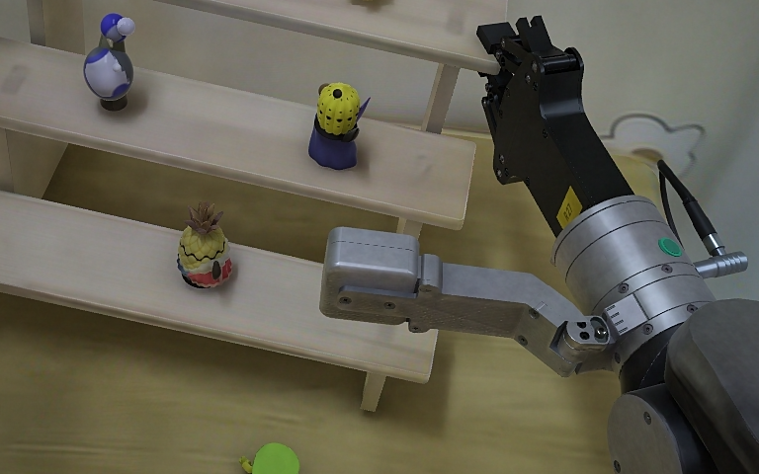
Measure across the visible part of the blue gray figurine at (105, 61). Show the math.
True size ≈ 2.5 cm
Edges: (84, 61), (131, 62)
Apparent size = √((131 - 84)² + (62 - 61)²) = 47 px
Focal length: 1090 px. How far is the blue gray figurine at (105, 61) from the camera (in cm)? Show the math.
Depth = focal length × true size / apparent size = 1090 × 2.5 / 47 = 58.0 cm
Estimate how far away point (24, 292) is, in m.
0.615
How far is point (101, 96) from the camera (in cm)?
60.2
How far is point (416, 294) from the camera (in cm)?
49.1
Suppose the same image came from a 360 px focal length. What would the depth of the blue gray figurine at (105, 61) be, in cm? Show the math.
Depth = focal length × true size / apparent size = 360 × 2.5 / 47 = 19.1 cm
